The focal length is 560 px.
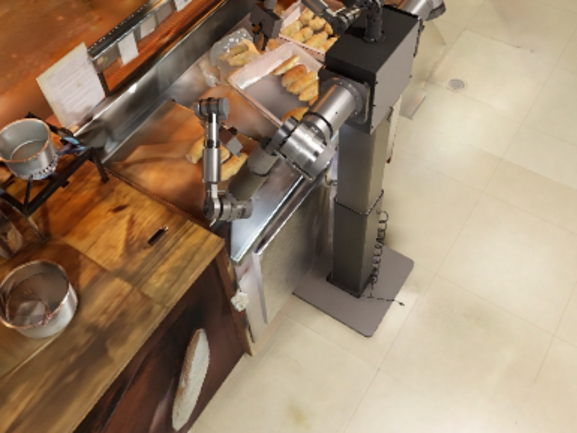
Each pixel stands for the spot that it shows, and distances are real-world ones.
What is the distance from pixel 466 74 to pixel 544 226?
120.9cm

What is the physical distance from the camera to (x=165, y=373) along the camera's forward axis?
80.41 inches

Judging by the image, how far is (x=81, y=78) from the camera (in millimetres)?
2052

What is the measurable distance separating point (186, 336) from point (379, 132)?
3.258ft

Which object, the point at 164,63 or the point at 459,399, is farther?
the point at 459,399

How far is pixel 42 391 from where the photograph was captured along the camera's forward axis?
1.593 meters

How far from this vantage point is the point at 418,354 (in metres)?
2.689

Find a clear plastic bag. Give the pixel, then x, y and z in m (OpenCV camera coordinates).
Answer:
(242, 33), at (-0.208, -0.820, 2.495)

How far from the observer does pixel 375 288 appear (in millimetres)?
2848

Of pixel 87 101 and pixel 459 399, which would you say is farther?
pixel 459 399

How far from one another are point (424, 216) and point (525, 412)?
1076mm

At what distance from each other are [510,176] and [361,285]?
1.144 m

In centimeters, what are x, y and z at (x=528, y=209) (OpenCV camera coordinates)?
(131.1, -4.2, 310.0)

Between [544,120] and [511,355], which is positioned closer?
[511,355]

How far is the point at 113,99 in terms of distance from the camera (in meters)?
2.180

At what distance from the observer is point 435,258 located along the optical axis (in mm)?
2961

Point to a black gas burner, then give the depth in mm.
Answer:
(69,146), 1878 mm

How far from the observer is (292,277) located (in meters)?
2.590

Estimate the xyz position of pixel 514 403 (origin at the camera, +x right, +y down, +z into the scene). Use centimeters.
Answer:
(100.2, 82.7, 254.9)

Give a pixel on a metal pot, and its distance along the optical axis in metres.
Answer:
(33, 135), 1.840 metres
